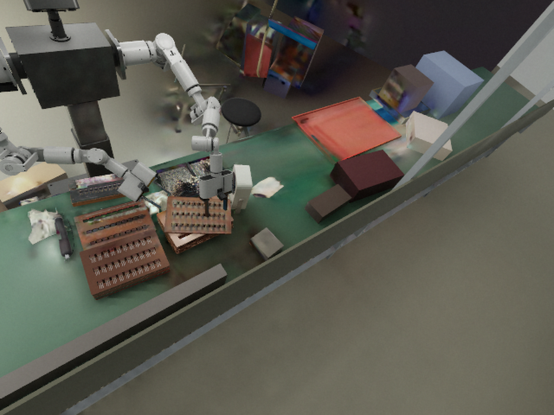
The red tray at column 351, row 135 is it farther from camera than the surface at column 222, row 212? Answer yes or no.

yes

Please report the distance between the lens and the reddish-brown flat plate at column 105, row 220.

Maybe 4.7 feet.

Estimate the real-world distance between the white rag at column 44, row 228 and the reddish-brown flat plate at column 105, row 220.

My estimate is 0.8 feet.

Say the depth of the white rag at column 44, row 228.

It's about 4.4 feet away.

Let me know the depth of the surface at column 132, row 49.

I'd say 4.3 feet.

